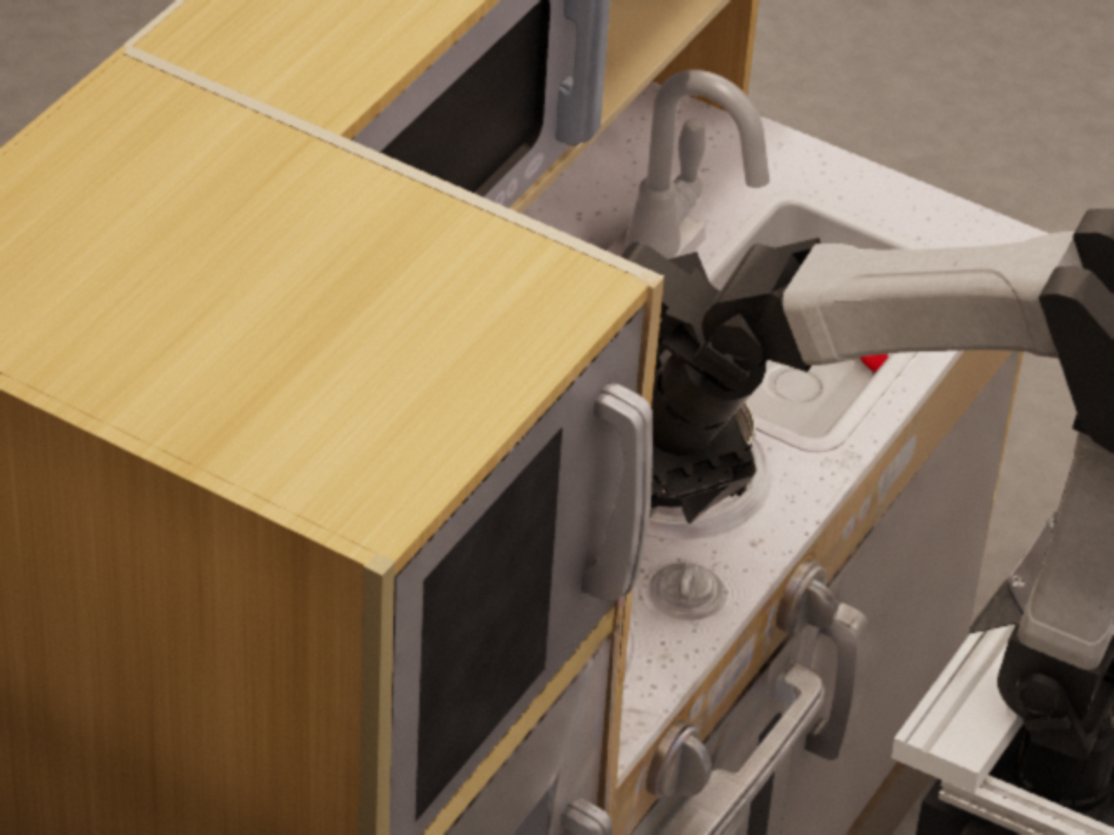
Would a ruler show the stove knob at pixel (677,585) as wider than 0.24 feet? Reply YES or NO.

NO

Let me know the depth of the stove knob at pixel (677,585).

About 7.9 feet

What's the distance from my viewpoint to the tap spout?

About 8.4 feet

